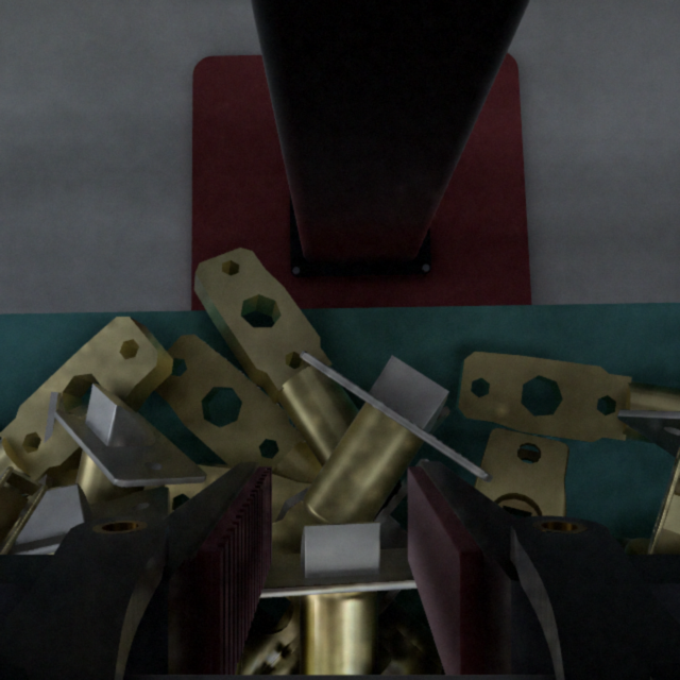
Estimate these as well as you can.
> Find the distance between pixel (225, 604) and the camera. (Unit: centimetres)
9.3 centimetres.
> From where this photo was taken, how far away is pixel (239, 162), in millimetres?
988 millimetres.
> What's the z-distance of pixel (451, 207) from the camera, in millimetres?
980 millimetres.
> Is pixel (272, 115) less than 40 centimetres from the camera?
No.
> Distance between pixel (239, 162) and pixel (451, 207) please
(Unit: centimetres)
30.5 centimetres.
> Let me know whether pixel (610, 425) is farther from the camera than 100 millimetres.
Yes.
